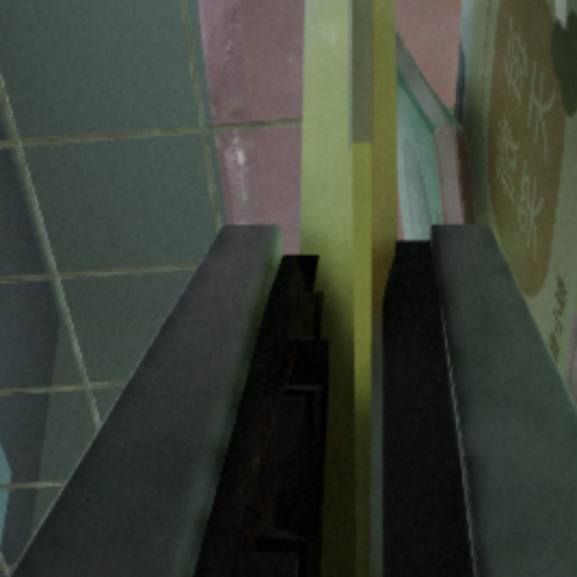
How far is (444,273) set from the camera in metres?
0.07

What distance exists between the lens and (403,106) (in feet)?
1.06

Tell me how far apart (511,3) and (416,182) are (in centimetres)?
8.5

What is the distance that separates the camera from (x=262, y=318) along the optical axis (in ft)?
0.23

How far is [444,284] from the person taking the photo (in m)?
0.07

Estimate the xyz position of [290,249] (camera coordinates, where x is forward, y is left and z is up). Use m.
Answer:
(0.520, -0.001, 0.016)

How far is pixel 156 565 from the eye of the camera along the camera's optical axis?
4.3 centimetres

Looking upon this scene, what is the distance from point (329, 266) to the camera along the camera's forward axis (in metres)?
0.07

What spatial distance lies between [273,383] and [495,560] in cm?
1.8

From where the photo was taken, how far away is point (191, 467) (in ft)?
0.16

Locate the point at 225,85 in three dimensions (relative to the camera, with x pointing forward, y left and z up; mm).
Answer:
(441, 21, 70)

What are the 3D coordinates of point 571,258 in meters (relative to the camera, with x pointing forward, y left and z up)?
(0.217, -0.048, 0.005)

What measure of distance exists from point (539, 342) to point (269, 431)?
1.6 centimetres

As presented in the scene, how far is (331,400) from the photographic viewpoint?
67 millimetres

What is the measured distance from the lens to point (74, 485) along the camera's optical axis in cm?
4.9
